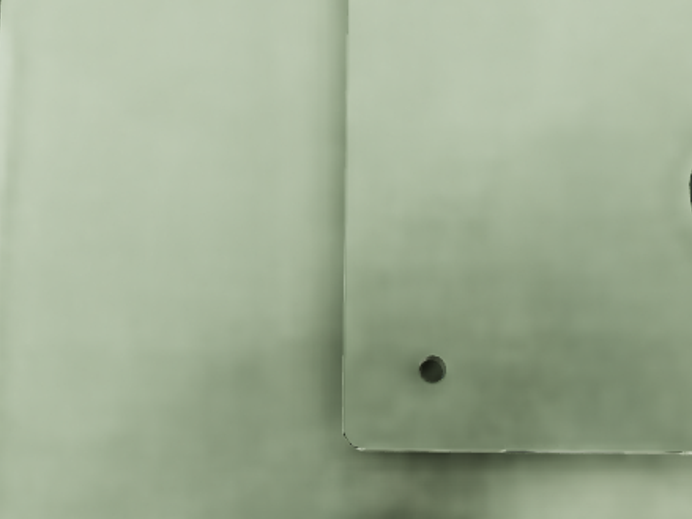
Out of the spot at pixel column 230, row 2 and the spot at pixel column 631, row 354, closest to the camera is the spot at pixel column 631, row 354.
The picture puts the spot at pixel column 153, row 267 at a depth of 132 millimeters.
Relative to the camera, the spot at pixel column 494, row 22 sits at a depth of 129 millimeters.
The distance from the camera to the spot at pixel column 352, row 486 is 125 millimeters.
